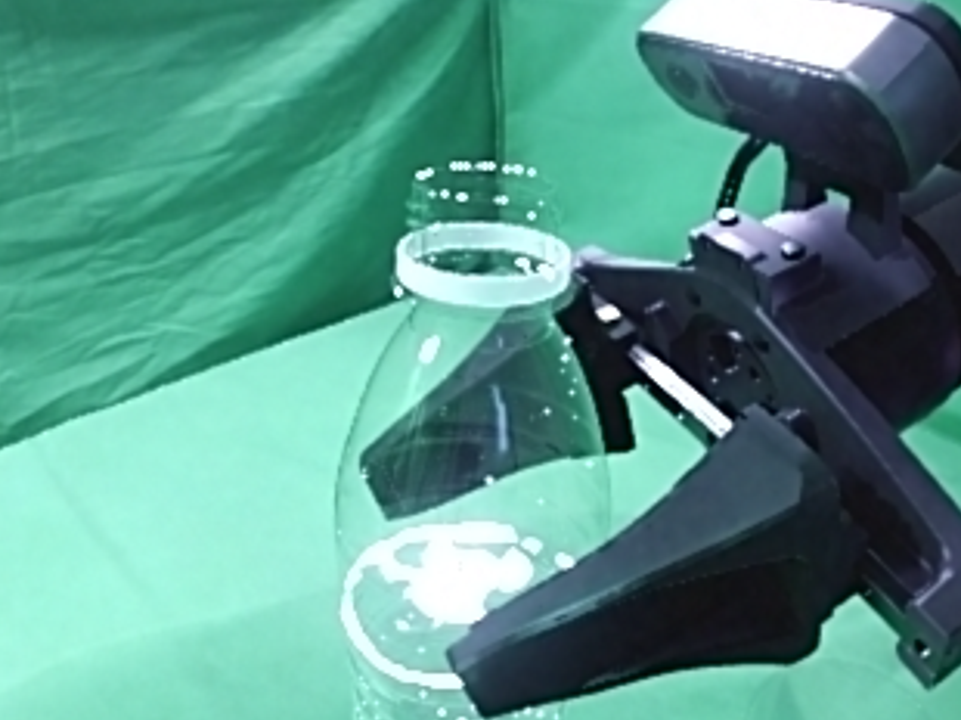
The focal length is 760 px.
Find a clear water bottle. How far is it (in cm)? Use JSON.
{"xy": [423, 436], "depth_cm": 13.0}
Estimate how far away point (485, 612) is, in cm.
13.4
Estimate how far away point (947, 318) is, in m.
0.142
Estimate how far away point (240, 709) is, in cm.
34.5
